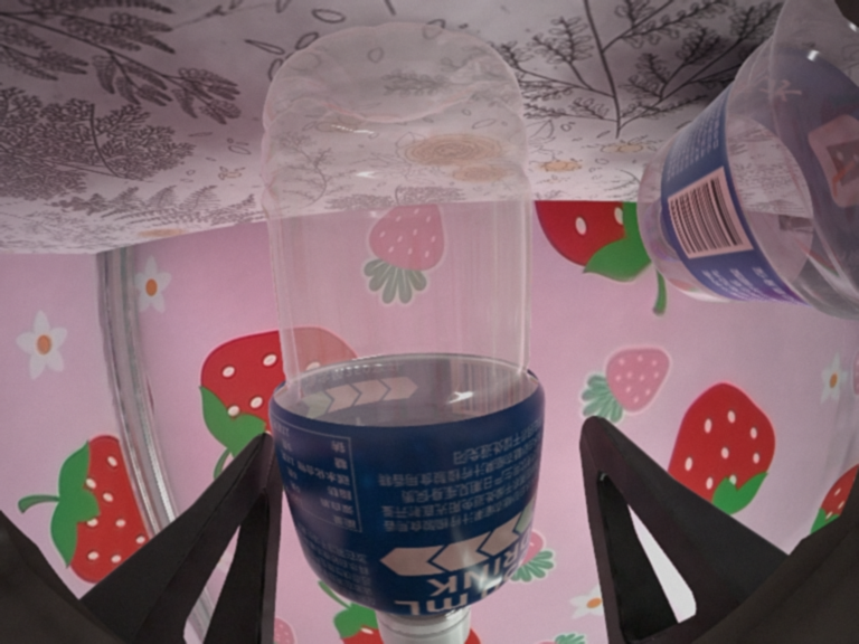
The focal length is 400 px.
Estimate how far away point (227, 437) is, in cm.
37.0
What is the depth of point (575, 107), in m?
0.102
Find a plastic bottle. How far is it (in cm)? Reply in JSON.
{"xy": [364, 349], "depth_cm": 6.7}
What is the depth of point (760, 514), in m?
0.340
